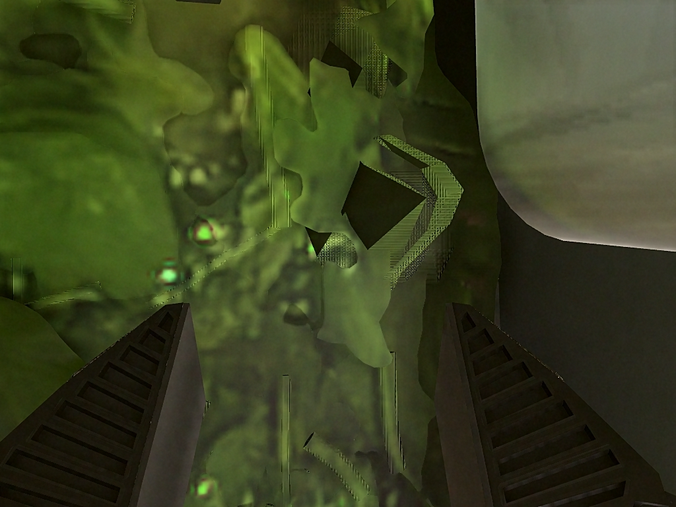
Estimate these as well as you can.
Question: aim check on the spot at pixel (230, 63), tolerance 0.71in
Answer: No.

Question: aim check on the spot at pixel (342, 177), tolerance 0.8in
Answer: Yes.

Question: aim check on the spot at pixel (373, 180), tolerance 1.1in
Answer: Yes.

Question: Going 10in along the direction the fingers point: short of the spot at pixel (230, 63) still?
Answer: No.

